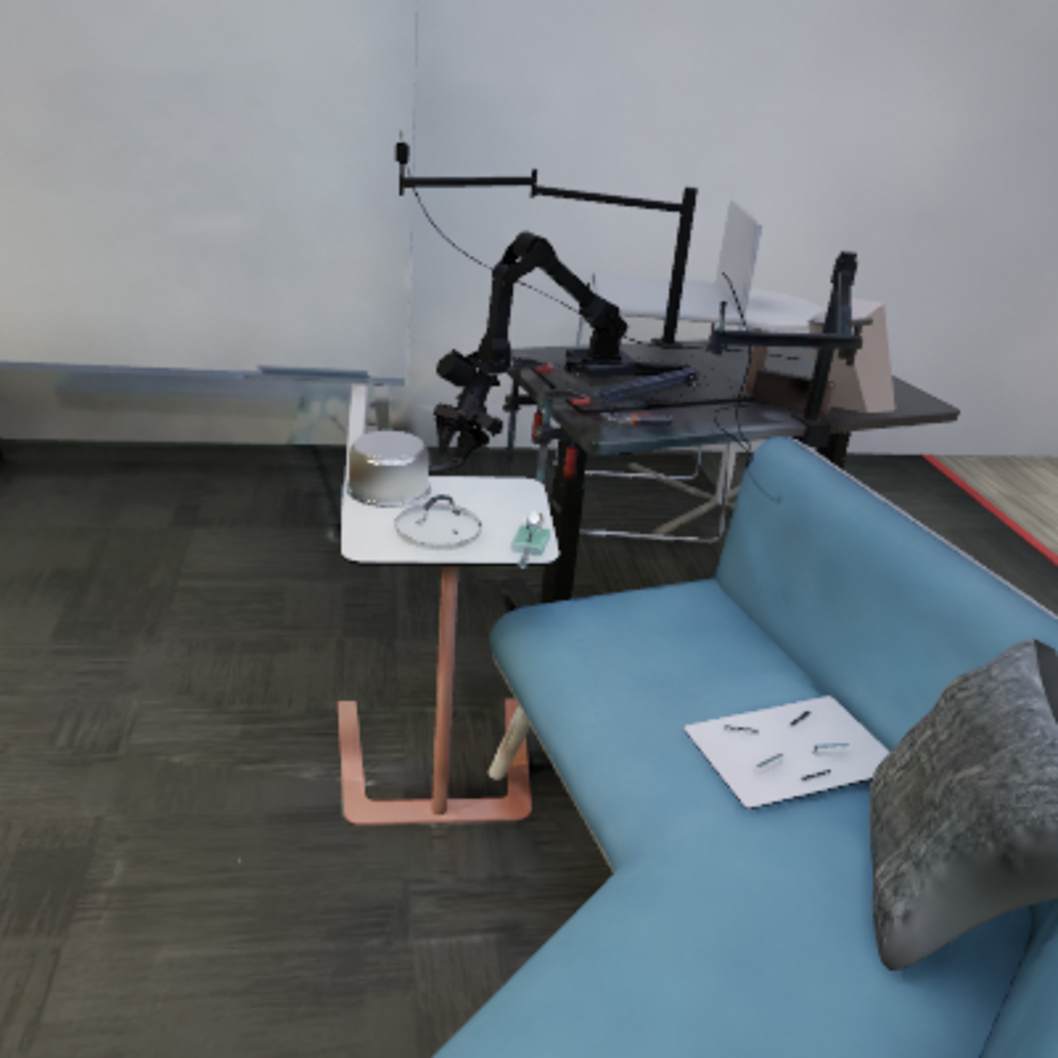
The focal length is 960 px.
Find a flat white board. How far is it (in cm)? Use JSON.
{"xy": [813, 731], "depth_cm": 162.5}
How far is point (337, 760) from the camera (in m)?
2.137
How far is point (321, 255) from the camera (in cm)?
278.1
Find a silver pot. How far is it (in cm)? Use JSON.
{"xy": [382, 461], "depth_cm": 186.0}
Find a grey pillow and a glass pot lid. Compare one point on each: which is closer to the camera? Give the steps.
Grey pillow: at (1014, 786), depth ≈ 116.0 cm
Glass pot lid: at (432, 532), depth ≈ 177.0 cm
Compare the depths: 116.0 < 177.0
Closer to the camera: grey pillow
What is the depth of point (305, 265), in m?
2.790
